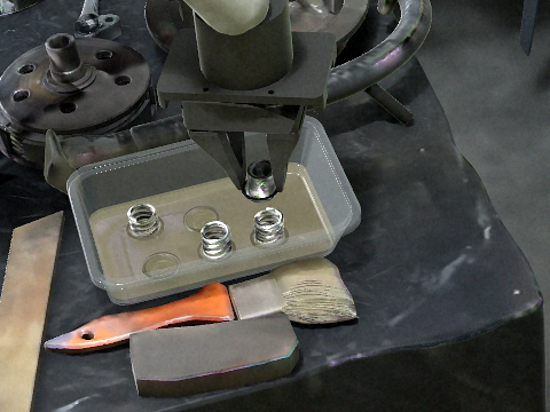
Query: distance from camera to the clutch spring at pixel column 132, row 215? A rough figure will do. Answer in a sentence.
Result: The z-distance from the camera to the clutch spring at pixel column 132, row 215 is 40 inches.
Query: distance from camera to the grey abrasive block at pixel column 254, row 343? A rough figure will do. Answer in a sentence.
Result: The z-distance from the camera to the grey abrasive block at pixel column 254, row 343 is 36 inches.
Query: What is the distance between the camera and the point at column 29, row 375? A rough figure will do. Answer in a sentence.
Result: As far as I can tell, the point at column 29, row 375 is 36 inches from the camera.
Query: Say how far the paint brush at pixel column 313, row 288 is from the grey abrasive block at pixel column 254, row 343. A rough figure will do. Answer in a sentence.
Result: Taking depth into account, the paint brush at pixel column 313, row 288 and the grey abrasive block at pixel column 254, row 343 are 2 inches apart.
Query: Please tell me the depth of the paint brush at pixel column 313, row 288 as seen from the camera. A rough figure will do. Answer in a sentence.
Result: The range from the camera to the paint brush at pixel column 313, row 288 is 38 inches.
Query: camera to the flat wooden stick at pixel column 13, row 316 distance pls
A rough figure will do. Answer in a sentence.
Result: The flat wooden stick at pixel column 13, row 316 has a depth from the camera of 38 inches.
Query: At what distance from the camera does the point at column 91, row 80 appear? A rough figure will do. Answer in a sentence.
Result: The point at column 91, row 80 appears at a camera distance of 43 inches.
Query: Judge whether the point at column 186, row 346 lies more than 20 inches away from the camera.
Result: yes
